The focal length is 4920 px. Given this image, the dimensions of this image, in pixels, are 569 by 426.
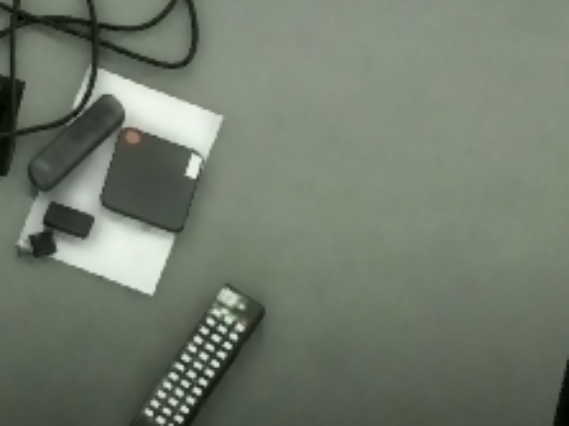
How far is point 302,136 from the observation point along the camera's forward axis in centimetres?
465.4

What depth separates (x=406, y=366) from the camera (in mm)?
4585

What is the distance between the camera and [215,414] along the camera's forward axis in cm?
455.4

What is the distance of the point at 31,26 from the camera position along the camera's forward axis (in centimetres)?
466.9

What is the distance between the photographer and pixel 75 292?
4583mm

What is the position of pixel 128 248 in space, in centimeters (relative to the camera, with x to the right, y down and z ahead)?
(-14.5, 3.3, 459.9)

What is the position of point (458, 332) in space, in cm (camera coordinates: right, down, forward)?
(16.2, 11.2, 460.0)

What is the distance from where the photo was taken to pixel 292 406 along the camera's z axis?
14.969 feet

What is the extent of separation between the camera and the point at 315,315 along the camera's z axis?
459.5 centimetres

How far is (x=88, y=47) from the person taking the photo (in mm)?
4667
